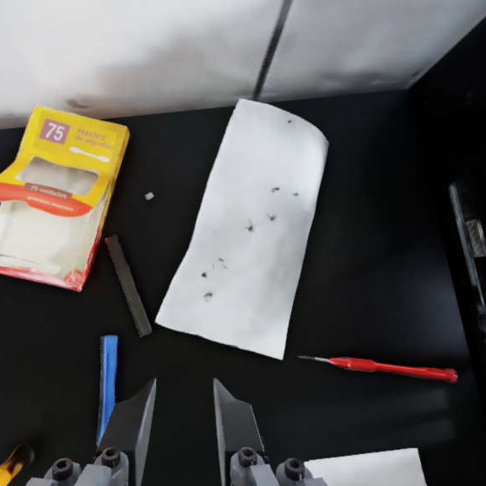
1. Teleop question: on the wrist feed, do I drive up or down to aim at the cotton swab box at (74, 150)? Tell me briefly.
In the picture, up.
2. Please report the left/right offset of the cotton swab box from the gripper. Tell me briefly.
0.097 m to the left, roughly.
3. How much does the wrist need to advance for the fingertips to be even with the cotton swab box? Tell me briefly.
About 0.139 m along the axis.
4. which one closer to gripper, the white paper towel at (268, 228) or the red precision screwdriver at (354, 363)? Answer in a sentence.
Go with the white paper towel.
